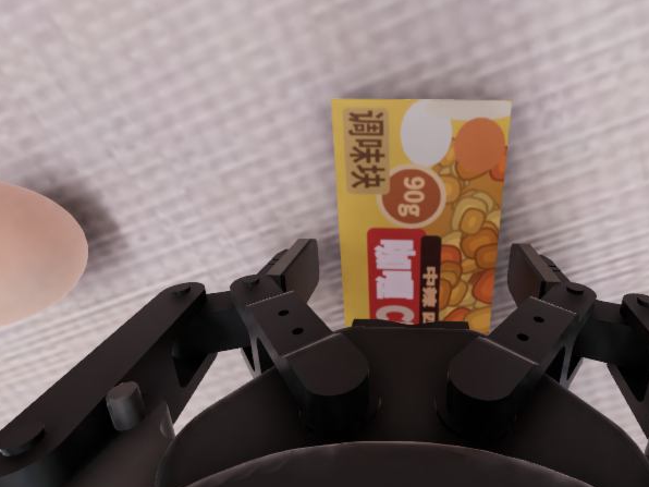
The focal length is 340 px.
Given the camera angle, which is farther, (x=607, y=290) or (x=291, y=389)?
(x=607, y=290)

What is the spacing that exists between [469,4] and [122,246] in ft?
0.663

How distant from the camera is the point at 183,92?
0.544 ft

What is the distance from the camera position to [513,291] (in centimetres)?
12.7

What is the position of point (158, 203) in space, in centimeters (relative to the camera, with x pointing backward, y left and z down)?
(-19.2, 7.3, -2.2)

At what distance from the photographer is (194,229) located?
19.2cm

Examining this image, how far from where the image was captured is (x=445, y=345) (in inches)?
3.02

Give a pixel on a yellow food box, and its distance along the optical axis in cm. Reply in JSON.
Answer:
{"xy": [439, 204], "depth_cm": 13.1}

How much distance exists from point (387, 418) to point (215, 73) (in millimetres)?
153

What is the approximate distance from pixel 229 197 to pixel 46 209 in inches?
2.71

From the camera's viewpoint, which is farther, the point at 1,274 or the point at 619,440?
the point at 1,274

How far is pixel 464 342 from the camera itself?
3.02 inches

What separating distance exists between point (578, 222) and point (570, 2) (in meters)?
0.094

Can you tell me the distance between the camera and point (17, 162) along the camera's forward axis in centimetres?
20.3

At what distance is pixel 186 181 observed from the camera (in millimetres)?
183

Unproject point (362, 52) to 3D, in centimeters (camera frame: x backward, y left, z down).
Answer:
(-13.6, -1.9, -8.1)

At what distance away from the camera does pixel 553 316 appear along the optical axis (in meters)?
0.071

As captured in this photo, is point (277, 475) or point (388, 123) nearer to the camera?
point (277, 475)
